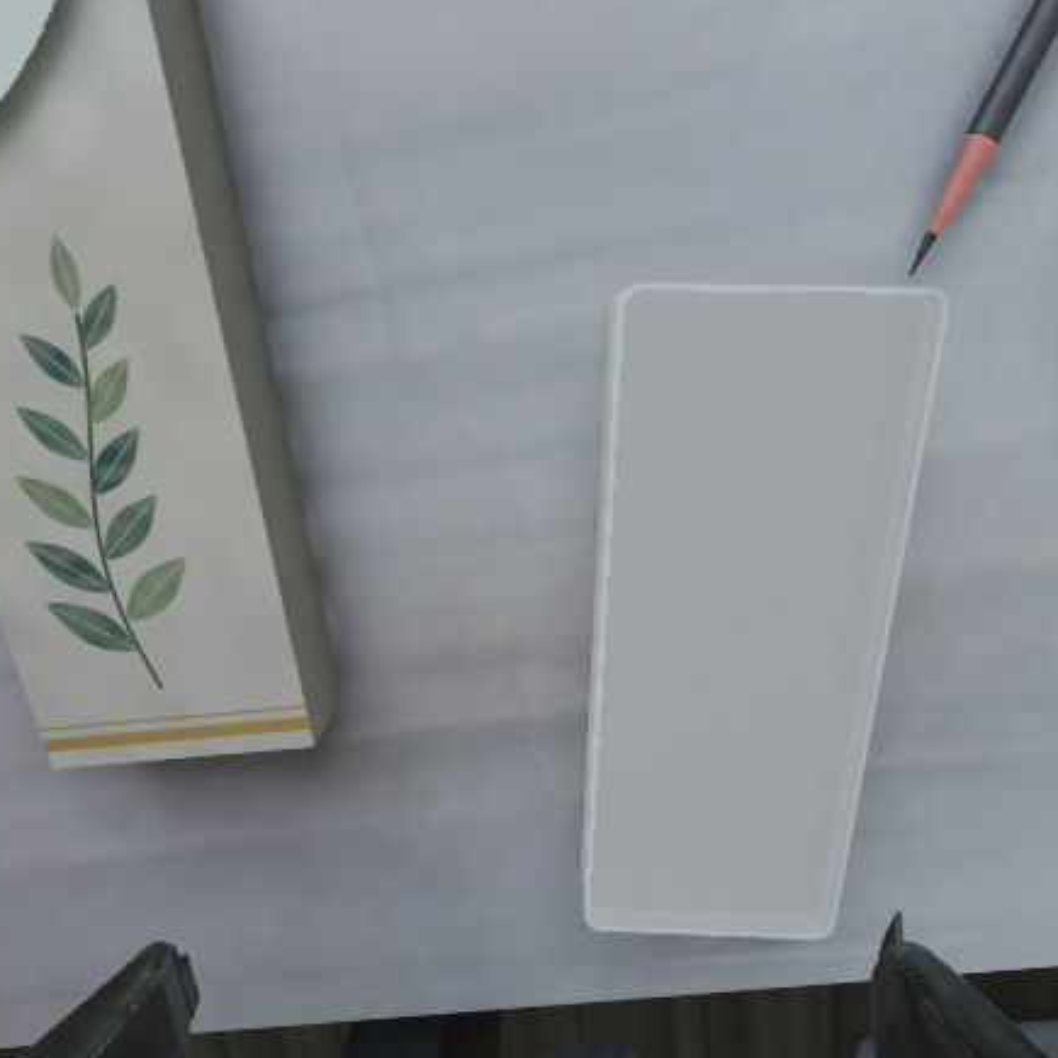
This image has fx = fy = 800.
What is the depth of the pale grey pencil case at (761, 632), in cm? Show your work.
Actual span ≈ 16.5 cm
Edge pixels: (746, 936), (779, 284)
Apparent span = √((779 − 746)² + (936 − 284)²) = 653 px
Depth = focal length × actual span / apparent span = 800 × 16.5 / 653 = 20.2 cm
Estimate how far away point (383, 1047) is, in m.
0.34
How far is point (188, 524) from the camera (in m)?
0.18
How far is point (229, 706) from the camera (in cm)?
19.8
